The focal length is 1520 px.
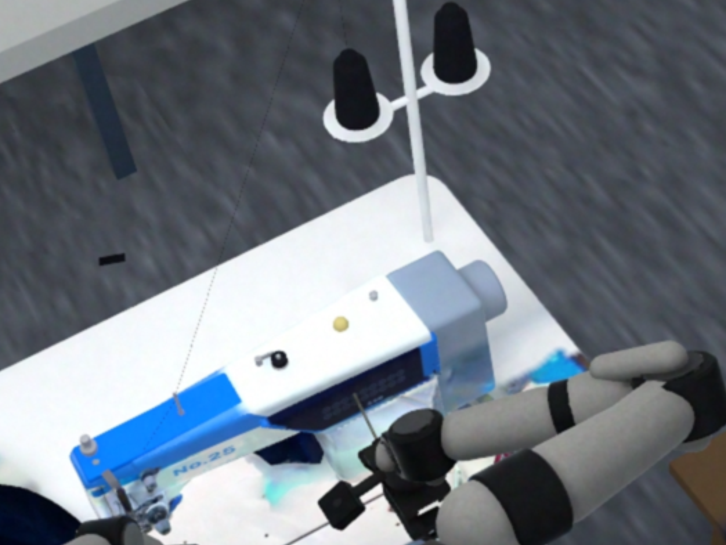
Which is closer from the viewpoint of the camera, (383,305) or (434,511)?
(434,511)

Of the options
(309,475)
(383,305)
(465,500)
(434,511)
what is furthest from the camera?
(309,475)

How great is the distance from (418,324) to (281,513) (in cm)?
34.0

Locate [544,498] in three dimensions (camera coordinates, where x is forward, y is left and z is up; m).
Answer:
(1.369, -0.163, -0.203)

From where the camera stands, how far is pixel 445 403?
6.566 feet

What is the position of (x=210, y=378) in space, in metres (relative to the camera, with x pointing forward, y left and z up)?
(1.871, 0.187, -0.130)

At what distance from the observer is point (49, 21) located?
104.8 centimetres

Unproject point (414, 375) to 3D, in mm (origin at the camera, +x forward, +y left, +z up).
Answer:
(1914, -64, -130)

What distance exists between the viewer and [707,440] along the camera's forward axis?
1.512 meters

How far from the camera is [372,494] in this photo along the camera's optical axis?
6.623 feet

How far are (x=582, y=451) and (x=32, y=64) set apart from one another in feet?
2.081

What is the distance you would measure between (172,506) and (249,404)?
18.4 centimetres

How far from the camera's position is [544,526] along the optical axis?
1370 millimetres

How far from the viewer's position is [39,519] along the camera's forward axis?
203.5 cm

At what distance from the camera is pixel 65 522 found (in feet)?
6.666

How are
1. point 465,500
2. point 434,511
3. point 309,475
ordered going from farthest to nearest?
point 309,475 → point 434,511 → point 465,500

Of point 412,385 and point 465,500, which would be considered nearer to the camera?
point 465,500

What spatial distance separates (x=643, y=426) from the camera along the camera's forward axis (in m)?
1.435

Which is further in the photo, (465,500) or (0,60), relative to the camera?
(465,500)

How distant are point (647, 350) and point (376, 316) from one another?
1.542ft

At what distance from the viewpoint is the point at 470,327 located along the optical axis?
1920 mm

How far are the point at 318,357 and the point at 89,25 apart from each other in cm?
86.8

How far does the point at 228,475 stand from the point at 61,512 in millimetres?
230
